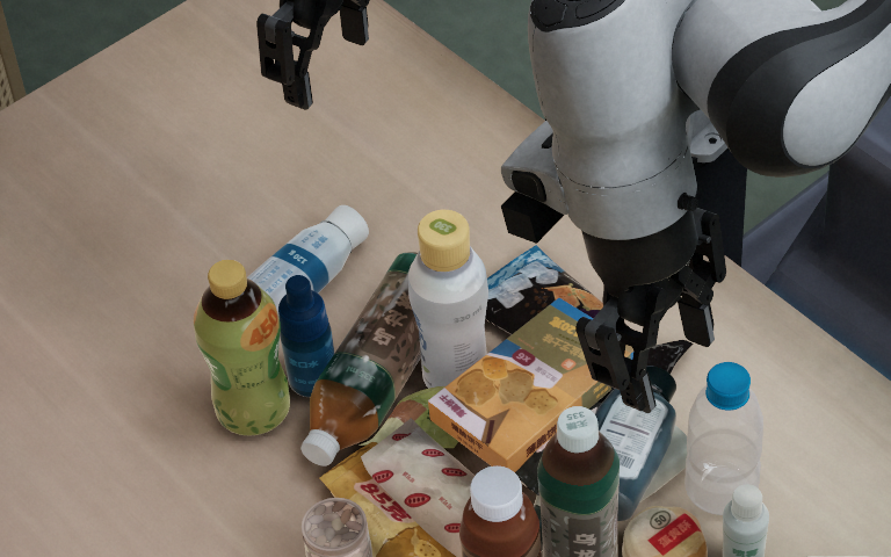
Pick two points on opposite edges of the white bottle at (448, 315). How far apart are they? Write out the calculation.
Real span ≈ 6.0 cm
Edges: (415, 320), (485, 311)
Span in the image = √((485 − 415)² + (320 − 311)²) = 71 px
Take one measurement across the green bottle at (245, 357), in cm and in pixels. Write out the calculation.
Real span ≈ 6.0 cm
Edges: (207, 365), (278, 352)
Span in the image = √((278 − 207)² + (365 − 352)²) = 72 px
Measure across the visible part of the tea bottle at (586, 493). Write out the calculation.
Real span ≈ 6.1 cm
Edges: (539, 493), (618, 493)
Span in the image = 618 − 539 = 79 px
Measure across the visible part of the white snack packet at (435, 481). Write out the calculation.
Real span ≈ 6.1 cm
Edges: (406, 511), (456, 460)
Span in the image = √((456 − 406)² + (511 − 460)²) = 71 px
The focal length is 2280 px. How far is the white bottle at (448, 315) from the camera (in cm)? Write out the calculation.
Depth = focal length × real span / span in the image = 2280 × 6.0 / 71 = 192.7 cm
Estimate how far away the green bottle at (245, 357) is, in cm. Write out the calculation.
Depth = focal length × real span / span in the image = 2280 × 6.0 / 72 = 190.0 cm
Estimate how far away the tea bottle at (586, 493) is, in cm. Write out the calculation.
Depth = focal length × real span / span in the image = 2280 × 6.1 / 79 = 176.1 cm
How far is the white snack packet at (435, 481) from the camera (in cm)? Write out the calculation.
Depth = focal length × real span / span in the image = 2280 × 6.1 / 71 = 195.9 cm
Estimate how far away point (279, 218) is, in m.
2.146
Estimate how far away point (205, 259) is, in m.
2.118
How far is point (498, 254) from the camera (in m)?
2.100
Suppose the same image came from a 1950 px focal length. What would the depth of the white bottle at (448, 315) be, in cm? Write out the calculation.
Depth = focal length × real span / span in the image = 1950 × 6.0 / 71 = 164.8 cm
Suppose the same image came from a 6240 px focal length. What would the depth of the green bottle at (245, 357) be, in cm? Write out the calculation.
Depth = focal length × real span / span in the image = 6240 × 6.0 / 72 = 520.0 cm
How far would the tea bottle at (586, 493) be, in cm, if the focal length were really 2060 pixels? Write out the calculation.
Depth = focal length × real span / span in the image = 2060 × 6.1 / 79 = 159.1 cm
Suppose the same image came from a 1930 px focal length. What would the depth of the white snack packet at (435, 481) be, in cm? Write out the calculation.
Depth = focal length × real span / span in the image = 1930 × 6.1 / 71 = 165.8 cm
